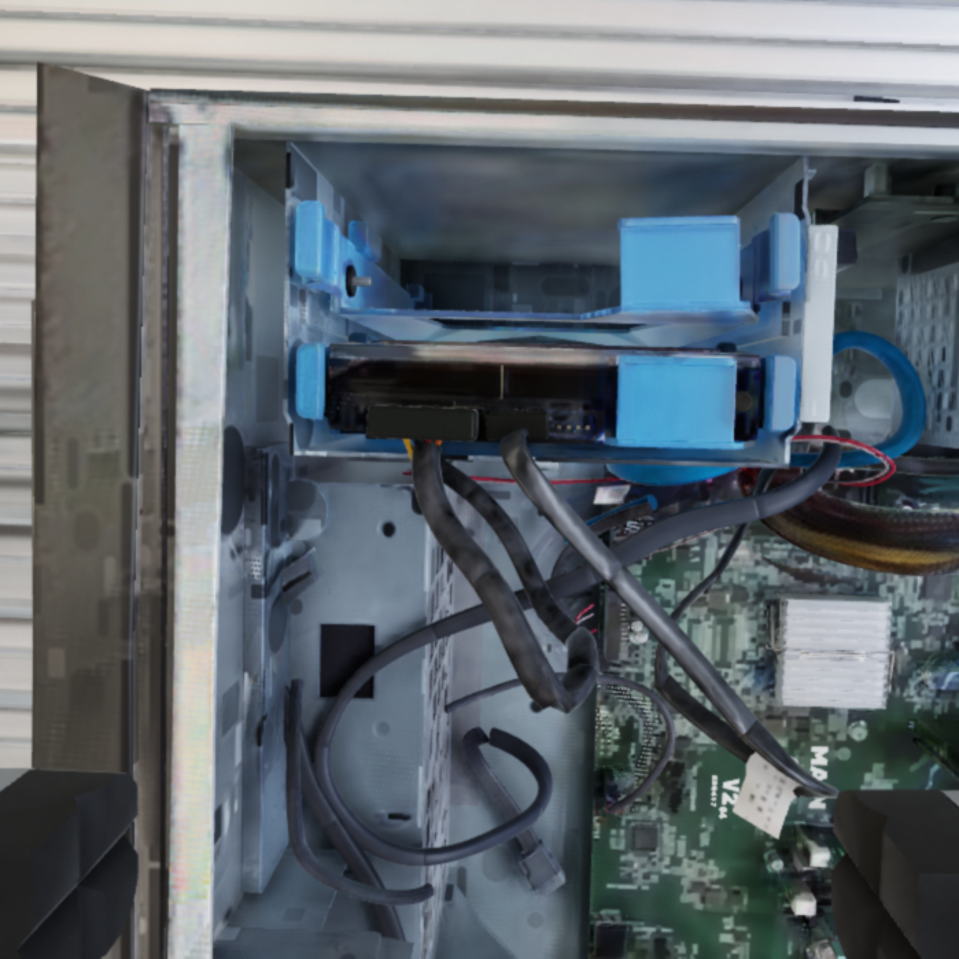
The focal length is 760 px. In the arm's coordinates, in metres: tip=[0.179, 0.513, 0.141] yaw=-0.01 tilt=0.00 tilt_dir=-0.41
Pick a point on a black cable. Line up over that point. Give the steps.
Black cable: at (767, 756)
Going straight down, the gripper lands at: (514, 511)
Error right in the image ≈ 0.054 m
Error up in the image ≈ -0.023 m
Image right, in the arm's axes = (cos(yaw), sin(yaw)) = (cos(-0.01), sin(-0.01)) = (1.000, -0.010)
Image up, in the arm's axes = (-sin(yaw), cos(yaw)) = (0.010, 1.000)
Move = error right · image right + error up · image up = 0.054 · (1.000, -0.010) + (-0.023) · (0.010, 1.000) = (0.054, -0.024) m
Target = tip + move = (0.179, 0.513) + (0.054, -0.024) = (0.233, 0.489) m
Length of the move = √(0.054² + (-0.024)²) = 0.059 m
Lined up already (within 0.02 m)? 0.059 ≥ 0.02, so no
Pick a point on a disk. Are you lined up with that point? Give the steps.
Disk: at (469, 375)
Going straight down, the gripper lands at: (514, 511)
Error right in the image ≈ -0.010 m
Error up in the image ≈ 0.054 m
Image right, in the arm's axes = (cos(yaw), sin(yaw)) = (cos(-0.01), sin(-0.01)) = (1.000, -0.010)
Image up, in the arm's axes = (-sin(yaw), cos(yaw)) = (0.010, 1.000)
Move = error right · image right + error up · image up = -0.010 · (1.000, -0.010) + 0.054 · (0.010, 1.000) = (-0.009, 0.054) m
Target = tip + move = (0.179, 0.513) + (-0.009, 0.054) = (0.170, 0.567) m
Length of the move = √((-0.009)² + 0.054²) = 0.055 m
Lined up (within 0.02 m)? 0.055 ≥ 0.02, so no
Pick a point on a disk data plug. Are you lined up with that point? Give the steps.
Disk data plug: at (495, 425)
Going straight down, the gripper lands at: (514, 511)
Error right in the image ≈ -0.002 m
Error up in the image ≈ 0.042 m
Image right, in the arm's axes = (cos(yaw), sin(yaw)) = (cos(-0.01), sin(-0.01)) = (1.000, -0.010)
Image up, in the arm's axes = (-sin(yaw), cos(yaw)) = (0.010, 1.000)
Move = error right · image right + error up · image up = -0.002 · (1.000, -0.010) + 0.042 · (0.010, 1.000) = (-0.002, 0.042) m
Target = tip + move = (0.179, 0.513) + (-0.002, 0.042) = (0.177, 0.555) m
Length of the move = √((-0.002)² + 0.042²) = 0.042 m
Lined up (within 0.02 m)? 0.042 ≥ 0.02, so no
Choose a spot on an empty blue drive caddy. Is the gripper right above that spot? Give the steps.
Empty blue drive caddy: at (719, 286)
Going straight down, the gripper lands at: (514, 511)
Error right in the image ≈ 0.046 m
Error up in the image ≈ 0.074 m
Image right, in the arm's axes = (cos(yaw), sin(yaw)) = (cos(-0.01), sin(-0.01)) = (1.000, -0.010)
Image up, in the arm's axes = (-sin(yaw), cos(yaw)) = (0.010, 1.000)
Move = error right · image right + error up · image up = 0.046 · (1.000, -0.010) + 0.074 · (0.010, 1.000) = (0.047, 0.074) m
Target = tip + move = (0.179, 0.513) + (0.047, 0.074) = (0.226, 0.587) m
Length of the move = √(0.047² + 0.074²) = 0.088 m
Lined up (within 0.02 m)? 0.088 ≥ 0.02, so no
